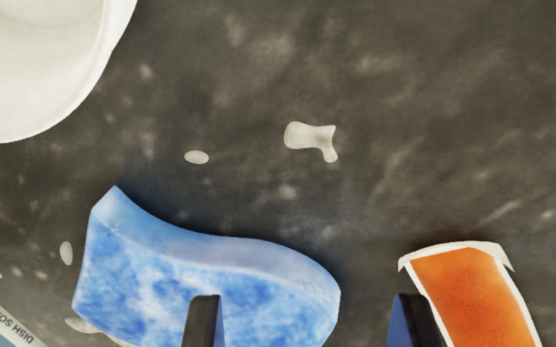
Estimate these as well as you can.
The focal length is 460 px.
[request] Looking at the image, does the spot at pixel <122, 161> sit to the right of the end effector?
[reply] no
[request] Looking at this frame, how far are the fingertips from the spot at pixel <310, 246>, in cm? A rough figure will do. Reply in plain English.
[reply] Estimated at 9 centimeters.
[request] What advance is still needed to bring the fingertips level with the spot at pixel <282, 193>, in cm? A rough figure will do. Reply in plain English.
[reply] Close to 8 centimeters.
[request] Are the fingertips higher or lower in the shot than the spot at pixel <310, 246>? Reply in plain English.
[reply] In the shot, the fingertips appear lower than the spot at pixel <310, 246>.
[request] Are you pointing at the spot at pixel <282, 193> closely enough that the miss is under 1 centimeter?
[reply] no
